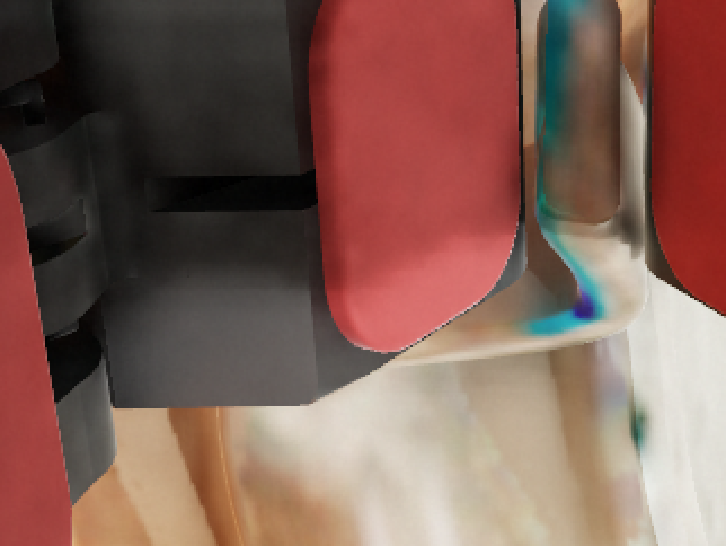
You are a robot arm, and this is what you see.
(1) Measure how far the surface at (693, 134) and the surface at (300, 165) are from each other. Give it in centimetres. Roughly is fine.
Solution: Estimated: 4 centimetres.
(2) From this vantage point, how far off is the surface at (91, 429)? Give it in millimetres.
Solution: I'd estimate 120 millimetres.
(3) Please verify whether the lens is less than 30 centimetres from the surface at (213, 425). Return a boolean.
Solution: True
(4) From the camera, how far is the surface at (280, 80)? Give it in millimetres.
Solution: The depth is 118 millimetres.
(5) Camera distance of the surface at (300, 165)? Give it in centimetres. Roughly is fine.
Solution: Close to 12 centimetres.
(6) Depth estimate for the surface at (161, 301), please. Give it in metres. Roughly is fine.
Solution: Roughly 0.13 metres.
